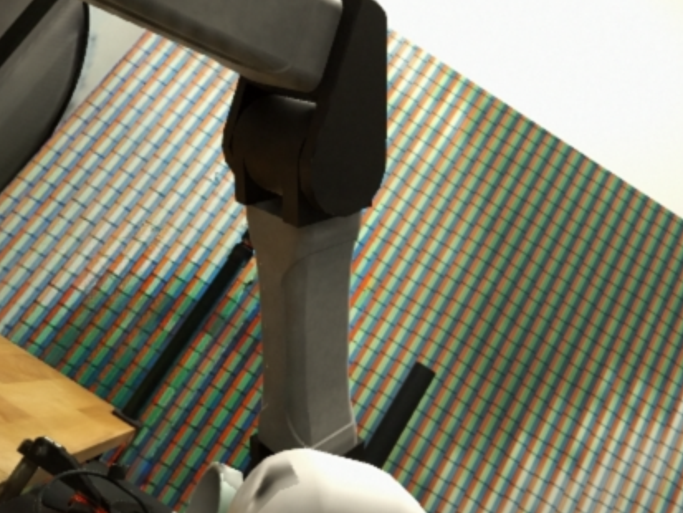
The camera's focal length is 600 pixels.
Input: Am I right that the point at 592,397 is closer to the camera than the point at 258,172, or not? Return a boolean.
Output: false
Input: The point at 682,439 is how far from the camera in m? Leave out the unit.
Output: 1.41
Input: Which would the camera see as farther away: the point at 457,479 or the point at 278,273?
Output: point at 457,479
